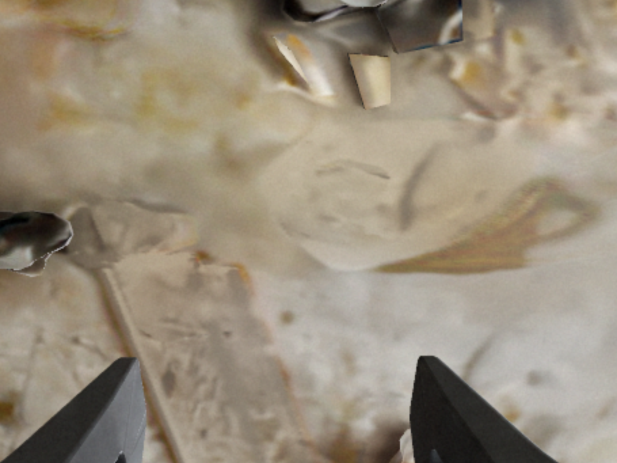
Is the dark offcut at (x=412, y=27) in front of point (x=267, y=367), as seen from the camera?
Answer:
Yes.
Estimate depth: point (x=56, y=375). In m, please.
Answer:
Around 0.218 m.
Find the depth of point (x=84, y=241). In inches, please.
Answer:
Around 8.0 in.
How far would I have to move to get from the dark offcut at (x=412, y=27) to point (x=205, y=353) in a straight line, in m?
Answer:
Around 0.118 m.
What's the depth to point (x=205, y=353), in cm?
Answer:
Around 21.9 cm.
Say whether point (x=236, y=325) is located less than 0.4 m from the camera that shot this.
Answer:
Yes.
